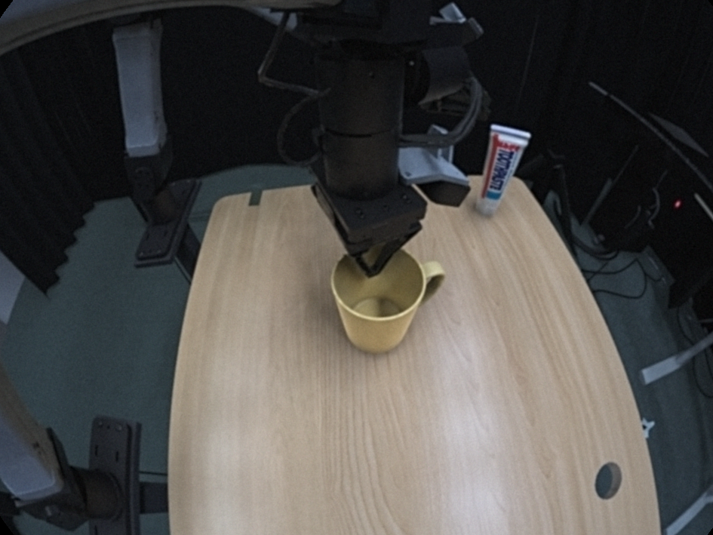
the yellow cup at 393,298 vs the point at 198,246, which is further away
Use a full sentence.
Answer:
Of the yellow cup at 393,298 and the point at 198,246, the one farther from the camera is the point at 198,246.
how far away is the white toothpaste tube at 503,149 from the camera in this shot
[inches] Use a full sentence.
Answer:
The white toothpaste tube at 503,149 is at a depth of 14.6 in.
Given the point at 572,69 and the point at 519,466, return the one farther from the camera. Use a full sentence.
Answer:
Of the point at 572,69 and the point at 519,466, the one with the larger depth is the point at 572,69.
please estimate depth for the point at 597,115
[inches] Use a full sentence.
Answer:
From the viewpoint of this photo, the point at 597,115 is 37.8 in away.
